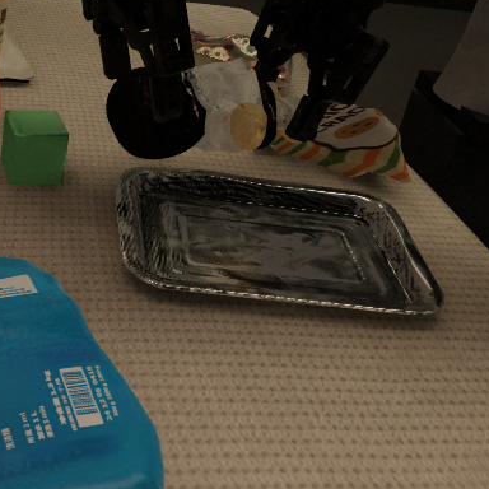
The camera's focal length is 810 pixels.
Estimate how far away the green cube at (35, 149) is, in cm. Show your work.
Physical size ≈ 6.8 cm
Edges: (35, 111), (35, 184)
Size in the image = 184 - 111 = 73 px
Depth = focal length · physical size / size in the image = 810 · 6.8 / 73 = 75.5 cm
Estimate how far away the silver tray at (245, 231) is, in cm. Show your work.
Physical size ≈ 25.8 cm
Edges: (118, 222), (420, 254)
Size in the image = √((420 - 118)² + (254 - 222)²) = 304 px
Depth = focal length · physical size / size in the image = 810 · 25.8 / 304 = 68.7 cm
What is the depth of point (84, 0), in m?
0.65
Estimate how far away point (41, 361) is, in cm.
42.2
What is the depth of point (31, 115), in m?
0.73
